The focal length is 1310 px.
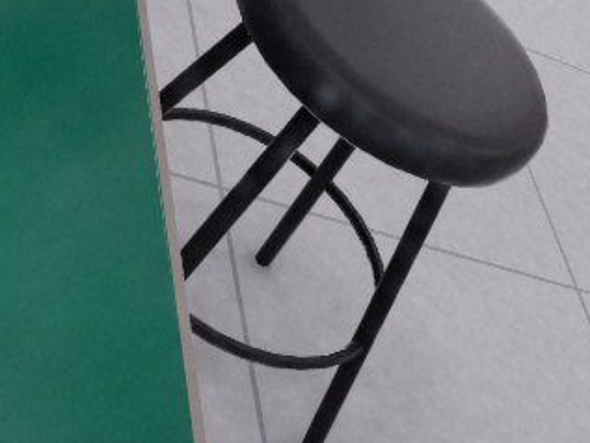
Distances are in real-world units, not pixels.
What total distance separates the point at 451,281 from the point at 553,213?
342 mm

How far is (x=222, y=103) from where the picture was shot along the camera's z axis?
1.752m

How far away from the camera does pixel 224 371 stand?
1427 millimetres

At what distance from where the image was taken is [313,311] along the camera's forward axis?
5.153 feet

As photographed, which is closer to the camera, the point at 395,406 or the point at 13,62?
the point at 13,62

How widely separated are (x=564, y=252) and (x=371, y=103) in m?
1.013

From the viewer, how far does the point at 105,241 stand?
0.326 meters

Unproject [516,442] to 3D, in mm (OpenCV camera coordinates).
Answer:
(272, 270, 1613)

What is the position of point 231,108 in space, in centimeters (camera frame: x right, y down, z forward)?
(-8.5, -15.1, 175.5)

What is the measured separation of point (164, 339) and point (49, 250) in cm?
3.5

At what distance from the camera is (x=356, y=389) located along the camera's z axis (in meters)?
1.520

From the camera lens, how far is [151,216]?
1.118 ft

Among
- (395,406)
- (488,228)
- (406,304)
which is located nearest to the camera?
(395,406)

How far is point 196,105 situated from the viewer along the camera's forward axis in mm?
1718

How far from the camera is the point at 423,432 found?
153.4cm

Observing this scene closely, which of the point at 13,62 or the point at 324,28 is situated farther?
the point at 324,28

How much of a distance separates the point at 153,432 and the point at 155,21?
1.543 meters
